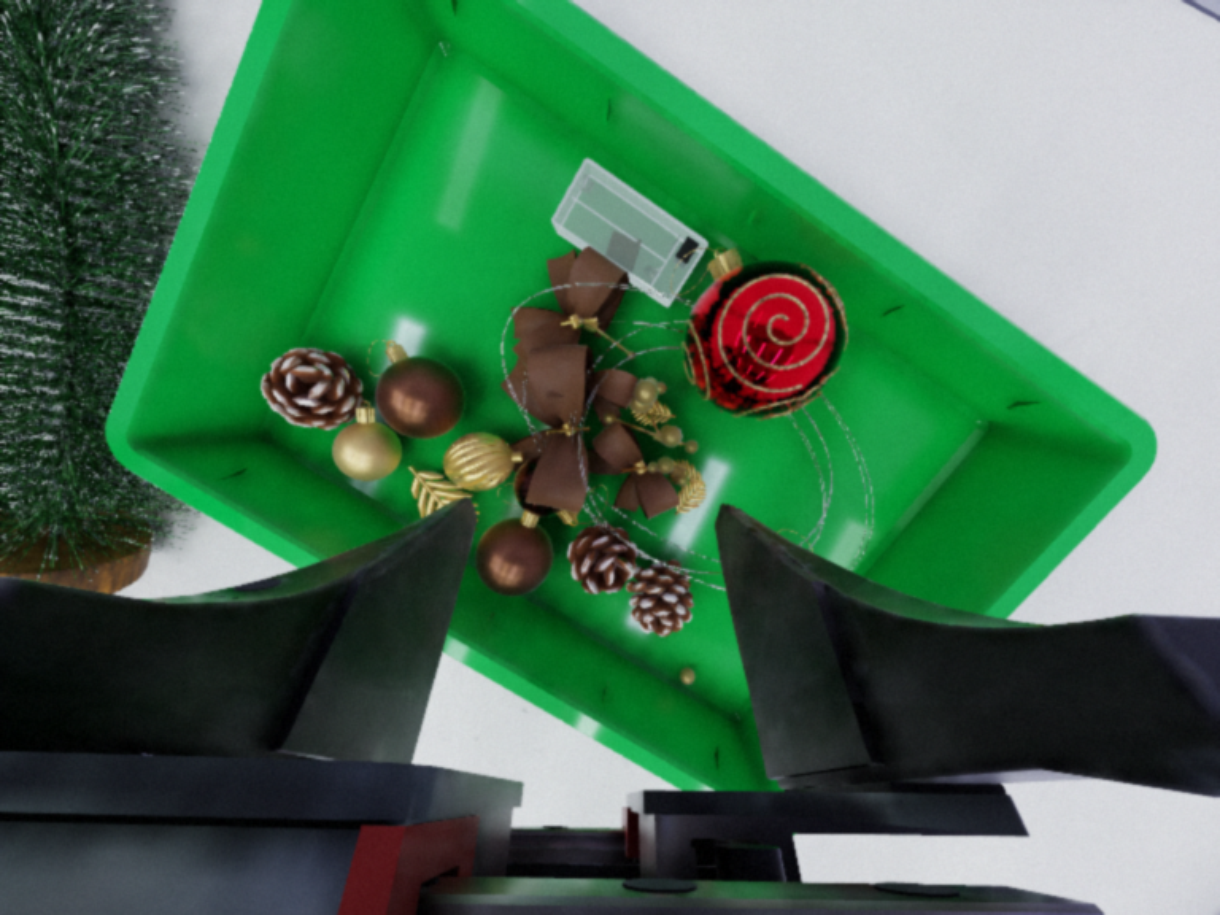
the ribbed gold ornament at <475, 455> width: 3.1cm
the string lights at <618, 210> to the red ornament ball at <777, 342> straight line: 9.6cm
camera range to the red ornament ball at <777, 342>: 14.6cm
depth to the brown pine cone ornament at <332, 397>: 19.5cm
